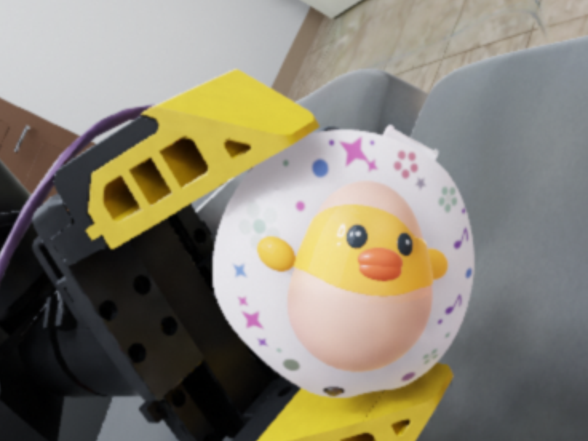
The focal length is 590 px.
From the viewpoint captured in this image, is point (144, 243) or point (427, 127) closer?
point (144, 243)

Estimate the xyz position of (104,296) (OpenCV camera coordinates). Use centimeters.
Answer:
(-5.8, 2.3, 17.2)

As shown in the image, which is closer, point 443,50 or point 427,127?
point 427,127

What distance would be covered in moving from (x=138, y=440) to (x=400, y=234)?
0.929 metres

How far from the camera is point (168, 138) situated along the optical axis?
5.50 inches

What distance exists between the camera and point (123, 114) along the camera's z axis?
24.8cm

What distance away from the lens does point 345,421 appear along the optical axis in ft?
0.522

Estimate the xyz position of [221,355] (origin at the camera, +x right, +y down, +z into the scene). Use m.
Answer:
(-0.026, 0.047, 0.201)

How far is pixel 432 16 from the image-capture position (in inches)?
66.85

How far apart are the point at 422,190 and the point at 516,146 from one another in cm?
27.5

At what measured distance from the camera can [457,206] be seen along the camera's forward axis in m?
0.149

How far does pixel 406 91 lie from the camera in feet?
2.120

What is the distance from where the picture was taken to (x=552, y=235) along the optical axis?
0.323 metres

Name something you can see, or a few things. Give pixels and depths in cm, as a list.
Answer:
- white round duckling toy (291, 261): 13.5 cm

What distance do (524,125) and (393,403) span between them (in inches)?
11.47

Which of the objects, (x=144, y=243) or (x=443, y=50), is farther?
(x=443, y=50)

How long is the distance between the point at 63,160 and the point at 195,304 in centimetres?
8.1

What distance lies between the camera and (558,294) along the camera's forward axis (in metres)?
0.300
